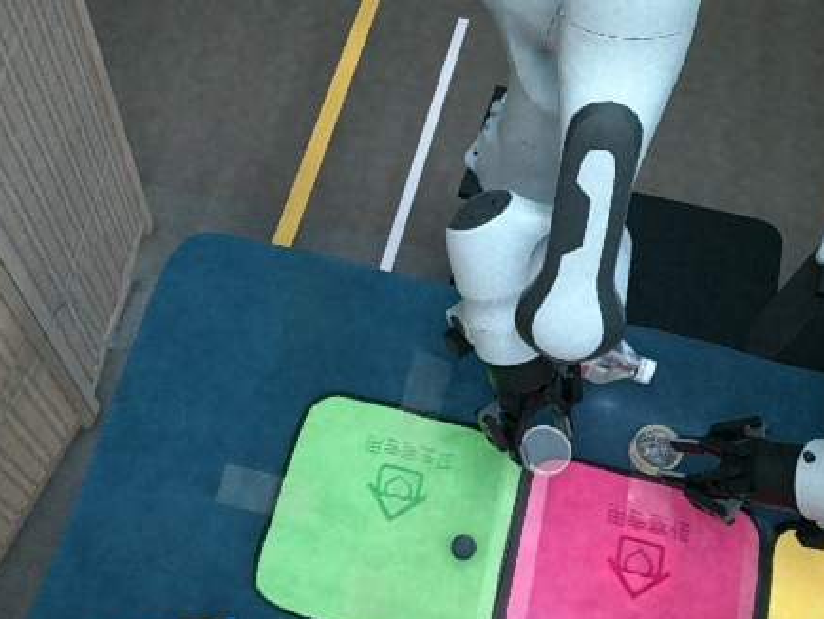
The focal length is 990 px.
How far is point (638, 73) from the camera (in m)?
0.809
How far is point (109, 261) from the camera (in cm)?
202.5
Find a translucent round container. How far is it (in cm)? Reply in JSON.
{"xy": [650, 439], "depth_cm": 123.8}
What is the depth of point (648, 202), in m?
2.052
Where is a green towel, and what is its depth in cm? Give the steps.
Pixel: (382, 545)
Edge pixels: (260, 597), (499, 485)
Apparent size = √((499 - 260)² + (597 - 485)²) = 264 px
True size ≈ 32.7 cm
Distance from the camera = focal length × true size / apparent size = 990 × 32.7 / 264 = 122.6 cm
